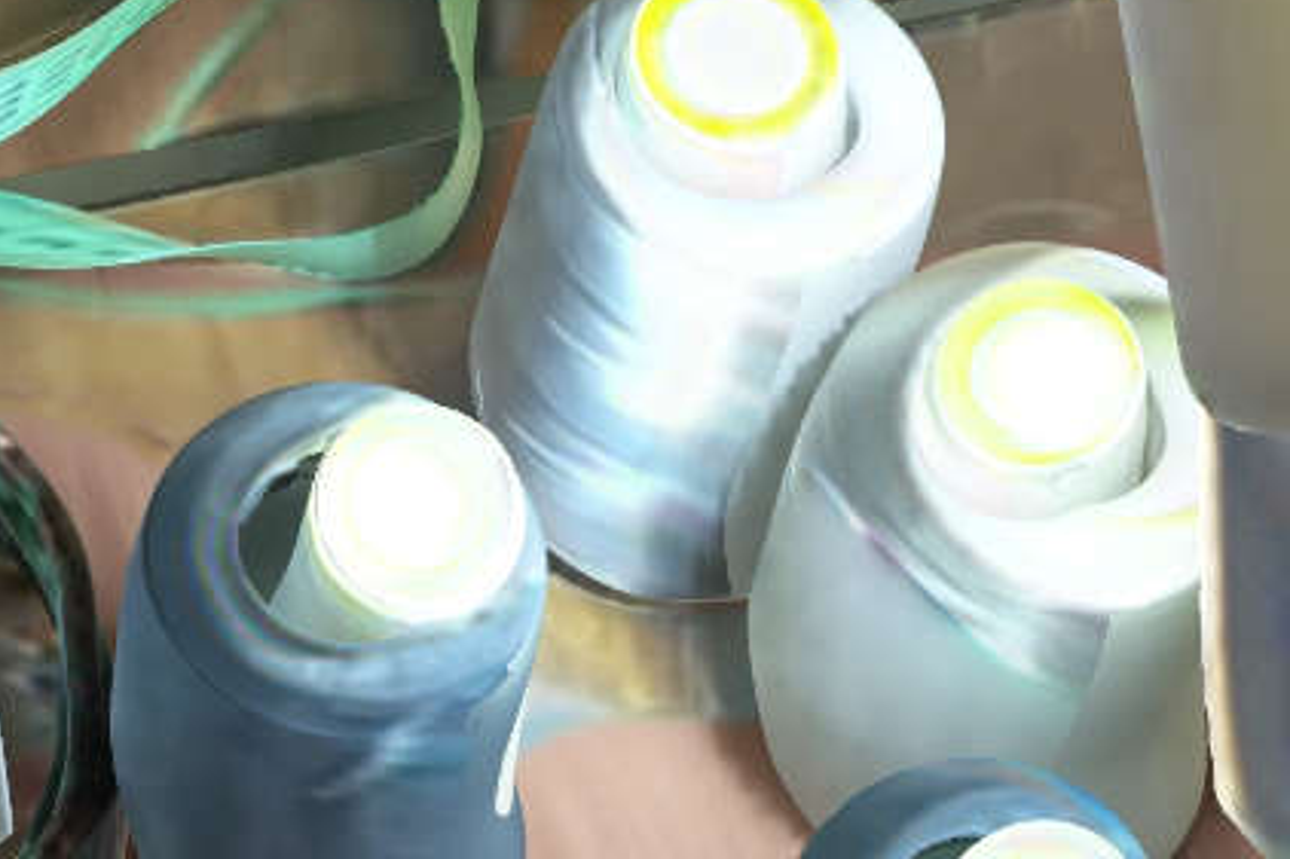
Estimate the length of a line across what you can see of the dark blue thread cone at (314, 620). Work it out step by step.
Physical size ≈ 5.4 cm
Opposite edges: (119, 620), (543, 620)
Size in pixels = 543 − 119 = 424 px
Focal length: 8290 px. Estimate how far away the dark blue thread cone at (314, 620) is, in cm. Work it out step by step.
Depth = focal length × physical size ÷ size in pixels = 8290 × 5.4 ÷ 424 = 105.6 cm
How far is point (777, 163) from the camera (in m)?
1.052
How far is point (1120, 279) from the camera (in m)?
1.054
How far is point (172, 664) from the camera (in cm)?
103.5
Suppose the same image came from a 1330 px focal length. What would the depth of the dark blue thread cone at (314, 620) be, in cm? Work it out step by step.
Depth = focal length × physical size ÷ size in pixels = 1330 × 5.4 ÷ 424 = 16.9 cm
